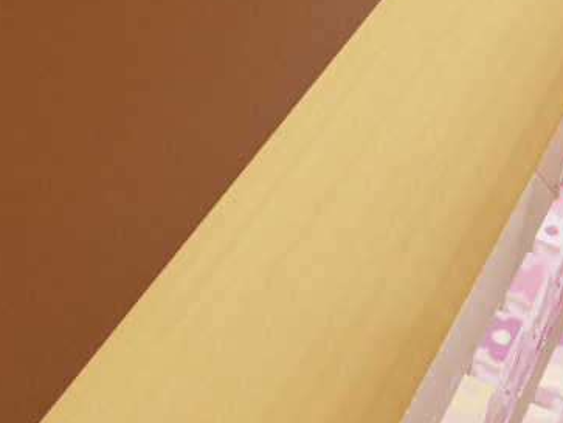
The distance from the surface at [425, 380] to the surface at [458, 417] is 5 cm.
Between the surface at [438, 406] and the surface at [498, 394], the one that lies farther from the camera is the surface at [438, 406].
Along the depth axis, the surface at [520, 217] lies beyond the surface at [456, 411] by 14 cm.
